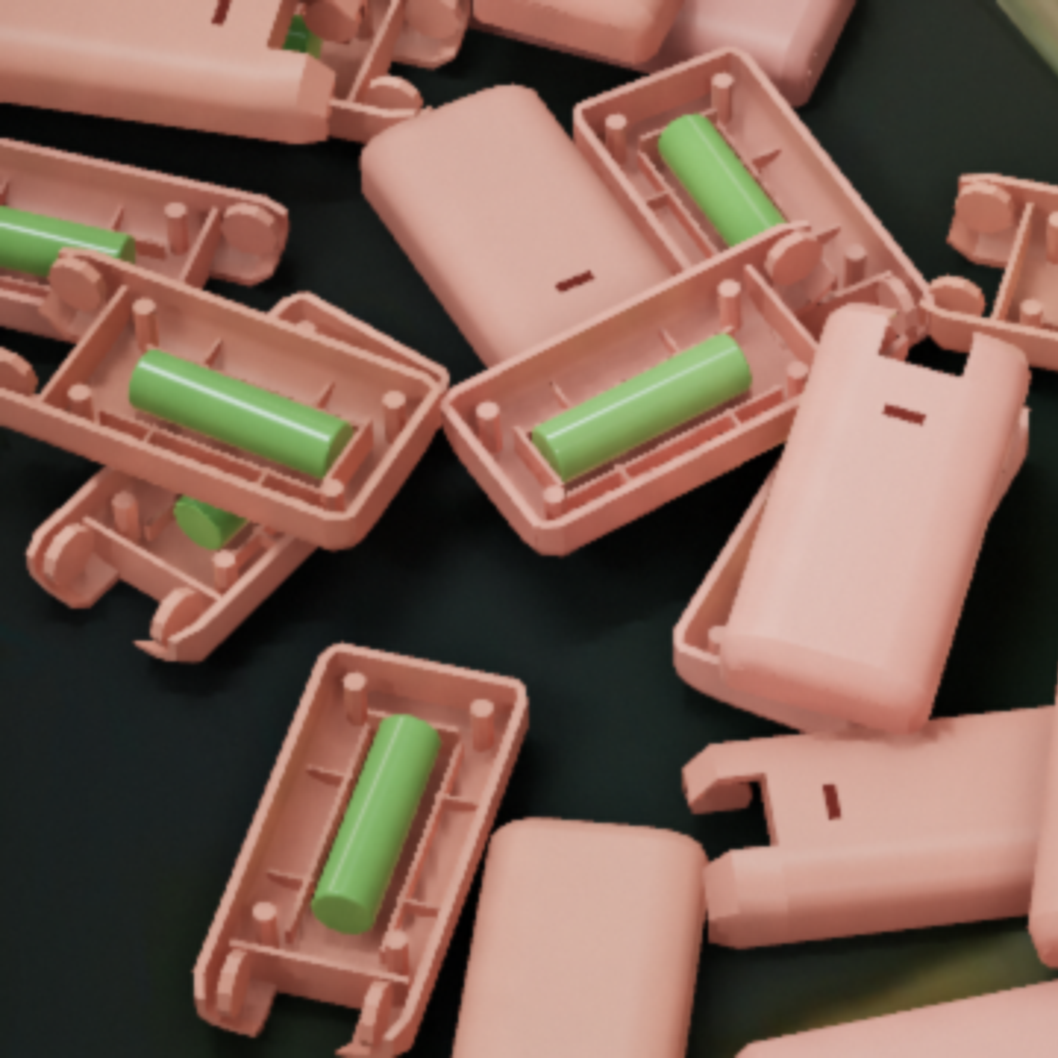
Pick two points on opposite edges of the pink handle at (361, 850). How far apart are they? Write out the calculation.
Real span ≈ 4.8 cm
Endpoints: (255, 812), (469, 890)
Apparent span = √((469 - 255)² + (890 - 812)²) = 228 px
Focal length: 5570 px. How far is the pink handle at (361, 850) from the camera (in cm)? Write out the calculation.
Distance = focal length · real span / apparent span = 5570 · 4.8 / 228 = 117.3 cm
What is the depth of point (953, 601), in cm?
117.6
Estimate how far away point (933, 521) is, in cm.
118.0
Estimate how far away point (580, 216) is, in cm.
126.4
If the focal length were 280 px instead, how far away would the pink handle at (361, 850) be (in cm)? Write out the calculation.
Distance = focal length · real span / apparent span = 280 · 4.8 / 228 = 5.9 cm
